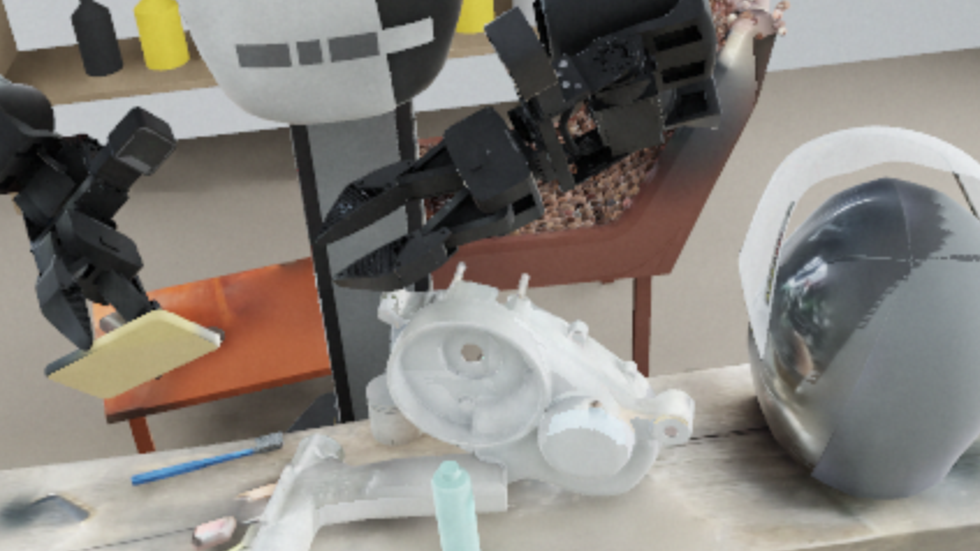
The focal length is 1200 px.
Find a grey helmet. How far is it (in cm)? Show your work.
Location: (832, 362)
Edge pixels: (881, 127), (881, 499)
Apparent size = 499 - 127 = 372 px
Actual size ~ 35.8 cm
Depth = focal length * actual size / apparent size = 1200 * 35.8 / 372 = 115.5 cm
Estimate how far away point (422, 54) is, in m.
1.125
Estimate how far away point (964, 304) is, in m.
1.035
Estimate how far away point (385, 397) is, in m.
1.281
